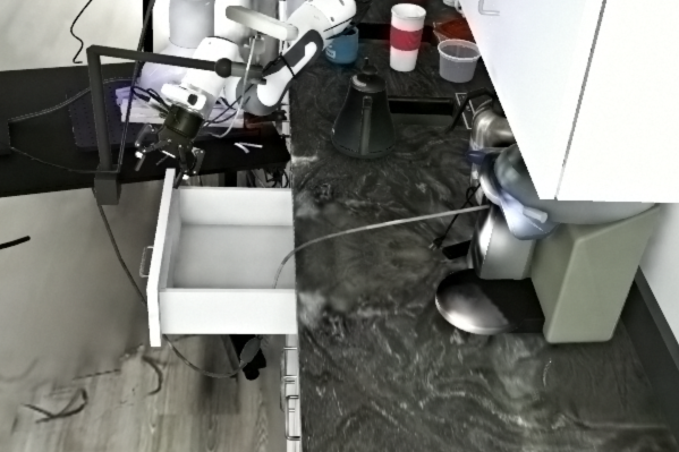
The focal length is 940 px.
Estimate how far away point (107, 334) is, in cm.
280.3
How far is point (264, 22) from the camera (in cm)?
179.0
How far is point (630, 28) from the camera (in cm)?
108.8
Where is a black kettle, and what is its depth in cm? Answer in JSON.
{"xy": [375, 126], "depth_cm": 208.8}
